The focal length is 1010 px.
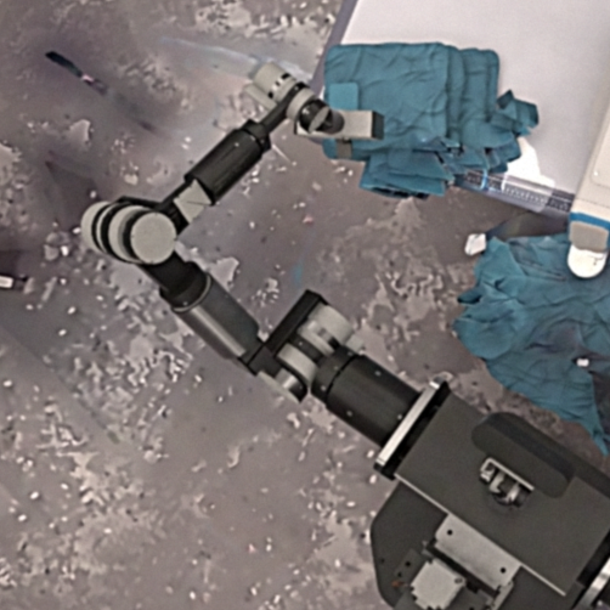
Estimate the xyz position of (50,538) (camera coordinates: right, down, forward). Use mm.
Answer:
(-682, 633, 2793)

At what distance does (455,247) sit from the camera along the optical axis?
2754mm

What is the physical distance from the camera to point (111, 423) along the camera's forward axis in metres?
2.839

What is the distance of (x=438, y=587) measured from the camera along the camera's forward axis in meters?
1.406

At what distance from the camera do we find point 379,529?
2.287 m

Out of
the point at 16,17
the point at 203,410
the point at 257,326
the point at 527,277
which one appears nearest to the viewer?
the point at 257,326

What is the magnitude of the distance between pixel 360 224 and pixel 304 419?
0.565 m

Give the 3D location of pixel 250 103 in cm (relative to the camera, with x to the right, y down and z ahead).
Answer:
(-15.0, -57.6, 299.5)

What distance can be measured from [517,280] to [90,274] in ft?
4.730

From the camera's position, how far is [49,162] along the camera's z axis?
10.123 feet

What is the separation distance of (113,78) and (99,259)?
1.815 feet

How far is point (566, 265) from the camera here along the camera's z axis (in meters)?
1.939

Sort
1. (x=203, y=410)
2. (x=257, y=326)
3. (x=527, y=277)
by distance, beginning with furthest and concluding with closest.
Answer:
(x=203, y=410)
(x=527, y=277)
(x=257, y=326)

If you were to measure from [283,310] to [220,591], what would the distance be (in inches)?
30.30

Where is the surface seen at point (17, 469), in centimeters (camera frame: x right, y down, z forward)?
(-78.3, 45.4, 286.4)

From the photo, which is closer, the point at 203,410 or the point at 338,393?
the point at 338,393

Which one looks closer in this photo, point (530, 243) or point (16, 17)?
point (530, 243)

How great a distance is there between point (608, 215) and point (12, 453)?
6.321 feet

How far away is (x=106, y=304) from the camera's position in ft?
9.621

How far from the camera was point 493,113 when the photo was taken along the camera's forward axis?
2.014 m

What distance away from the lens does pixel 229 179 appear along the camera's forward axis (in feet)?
5.098

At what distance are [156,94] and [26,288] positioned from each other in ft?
2.214
